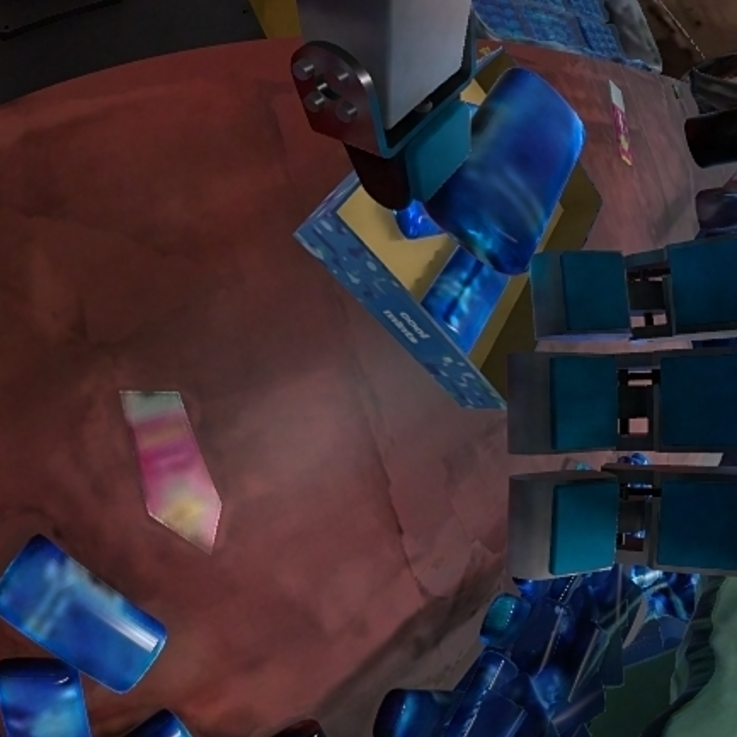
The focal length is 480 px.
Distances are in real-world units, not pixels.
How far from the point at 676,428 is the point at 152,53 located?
655mm

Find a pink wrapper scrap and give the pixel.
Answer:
(154, 441)

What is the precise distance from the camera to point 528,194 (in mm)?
120

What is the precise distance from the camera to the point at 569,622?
0.269 m

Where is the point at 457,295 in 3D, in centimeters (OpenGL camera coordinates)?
(4.2, 3.6, -22.7)

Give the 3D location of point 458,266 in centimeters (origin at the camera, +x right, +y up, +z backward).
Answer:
(4.4, 5.1, -23.2)

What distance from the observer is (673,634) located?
29.8cm

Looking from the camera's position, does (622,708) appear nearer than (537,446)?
No

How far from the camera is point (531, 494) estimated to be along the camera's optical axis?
10.2 centimetres

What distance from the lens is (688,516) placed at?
93 millimetres

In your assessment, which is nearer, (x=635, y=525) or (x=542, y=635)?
(x=635, y=525)

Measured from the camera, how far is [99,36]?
43.0cm

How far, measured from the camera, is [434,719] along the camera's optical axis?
21.7 centimetres

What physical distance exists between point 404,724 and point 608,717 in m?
0.171

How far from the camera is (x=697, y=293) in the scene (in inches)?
4.13

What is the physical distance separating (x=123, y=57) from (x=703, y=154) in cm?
76.6

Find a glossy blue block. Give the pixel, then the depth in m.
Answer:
(496,182), 0.115 m

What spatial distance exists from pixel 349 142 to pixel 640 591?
394mm

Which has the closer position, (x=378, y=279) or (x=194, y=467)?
(x=194, y=467)
